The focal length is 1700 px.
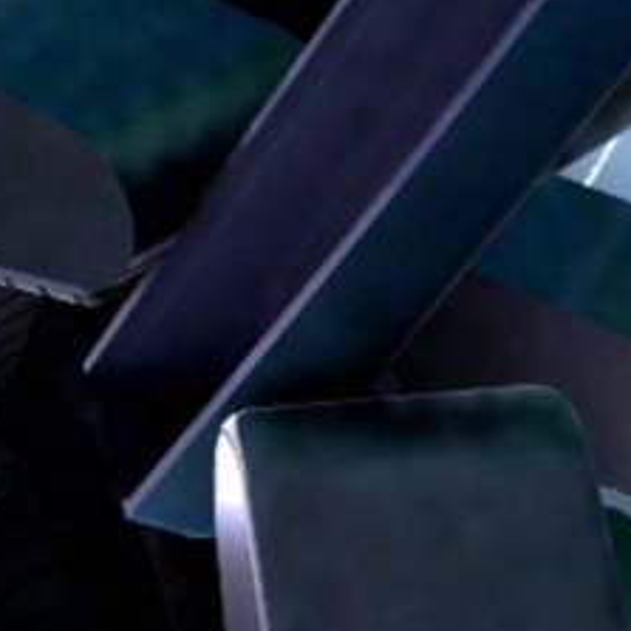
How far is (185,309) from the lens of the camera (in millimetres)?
122

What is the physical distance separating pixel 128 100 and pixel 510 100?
0.107 feet

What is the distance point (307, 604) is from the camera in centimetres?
9.5

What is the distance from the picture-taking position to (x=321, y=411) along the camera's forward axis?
10.2 cm

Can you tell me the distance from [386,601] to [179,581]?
0.09 m

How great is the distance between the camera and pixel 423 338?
184 millimetres

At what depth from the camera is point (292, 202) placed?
0.12 m

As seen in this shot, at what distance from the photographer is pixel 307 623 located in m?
0.10

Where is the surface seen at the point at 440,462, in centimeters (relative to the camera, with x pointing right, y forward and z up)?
(0.7, 9.9, -0.8)

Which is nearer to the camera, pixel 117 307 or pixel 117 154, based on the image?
pixel 117 154

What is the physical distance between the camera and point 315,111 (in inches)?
4.64

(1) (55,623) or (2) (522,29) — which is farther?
(1) (55,623)

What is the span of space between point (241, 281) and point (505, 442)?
0.03 meters

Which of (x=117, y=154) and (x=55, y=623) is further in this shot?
(x=55, y=623)

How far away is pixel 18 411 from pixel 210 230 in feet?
0.24

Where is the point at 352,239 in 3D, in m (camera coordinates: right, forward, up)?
(0.002, 0.101, 0.005)

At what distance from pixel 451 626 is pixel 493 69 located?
0.103 ft

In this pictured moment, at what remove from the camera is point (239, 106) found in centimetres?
12.3

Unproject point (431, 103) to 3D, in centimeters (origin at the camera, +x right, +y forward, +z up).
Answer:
(0.8, 11.7, 1.5)

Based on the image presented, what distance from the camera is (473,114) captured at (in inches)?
3.87

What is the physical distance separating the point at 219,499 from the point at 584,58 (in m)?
0.04
